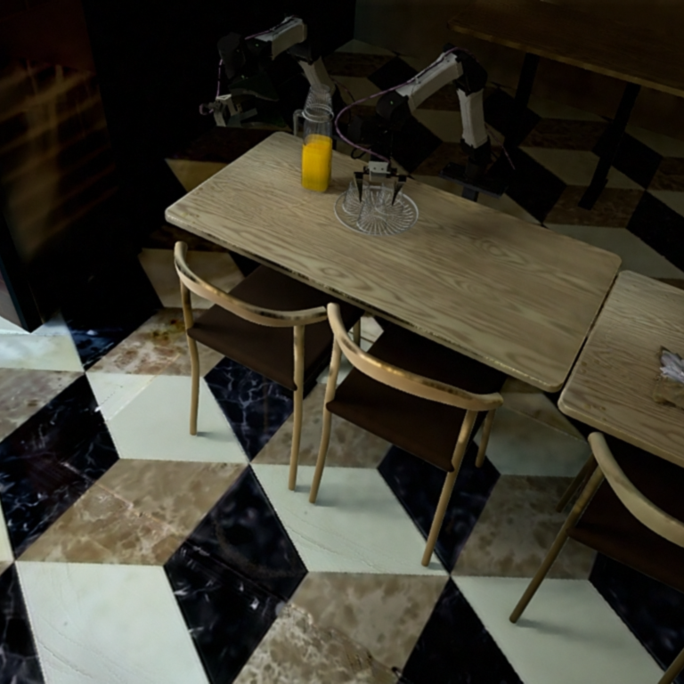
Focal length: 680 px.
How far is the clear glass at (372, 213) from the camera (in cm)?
187.5
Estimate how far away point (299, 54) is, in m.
1.976
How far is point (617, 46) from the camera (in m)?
3.050
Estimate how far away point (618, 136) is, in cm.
331.7
